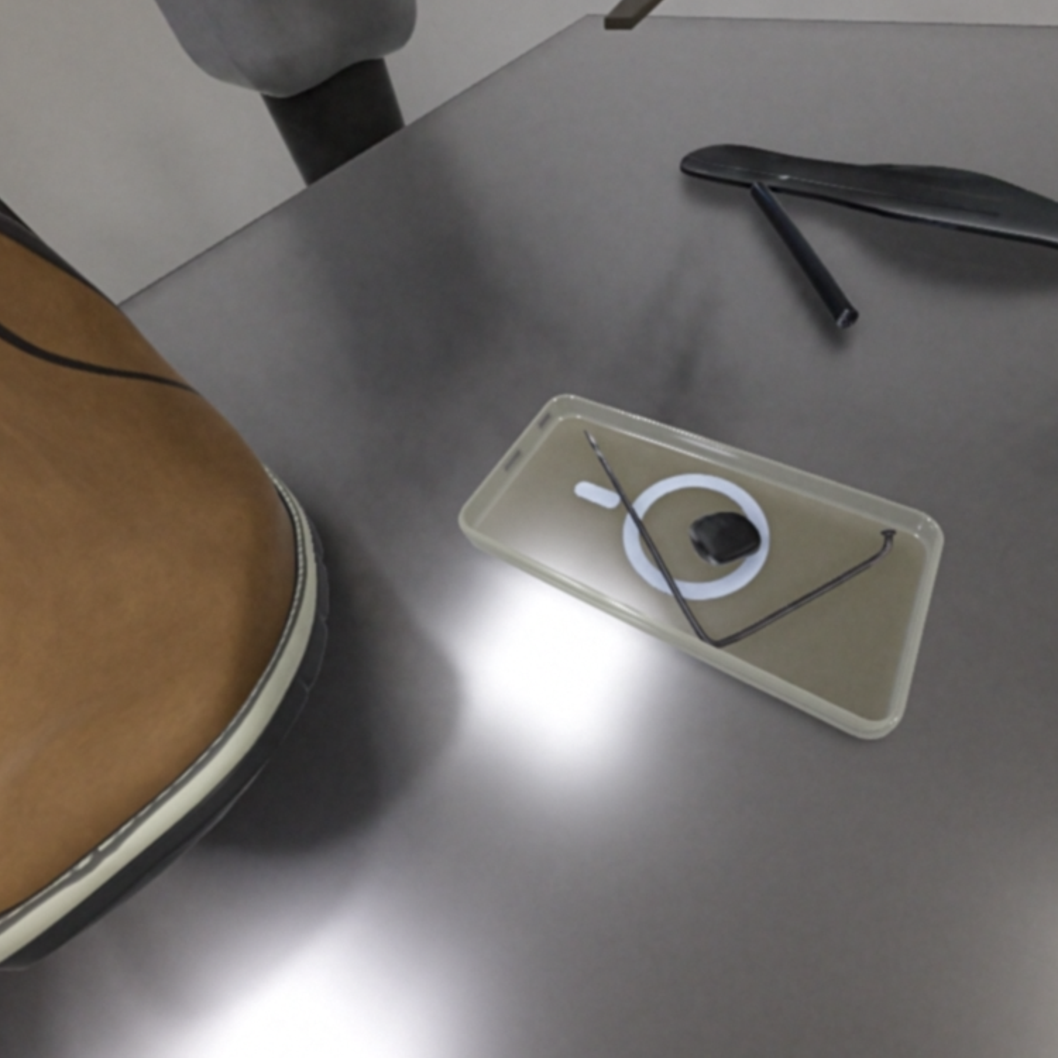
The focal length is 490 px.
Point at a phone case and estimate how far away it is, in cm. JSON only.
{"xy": [515, 517], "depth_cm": 20.0}
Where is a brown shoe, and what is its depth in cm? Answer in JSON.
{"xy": [126, 698], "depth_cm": 11.2}
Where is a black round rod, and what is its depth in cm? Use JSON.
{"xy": [830, 287], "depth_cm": 25.0}
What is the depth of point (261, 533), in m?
0.154
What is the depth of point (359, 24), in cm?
44.3
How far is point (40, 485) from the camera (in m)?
0.137
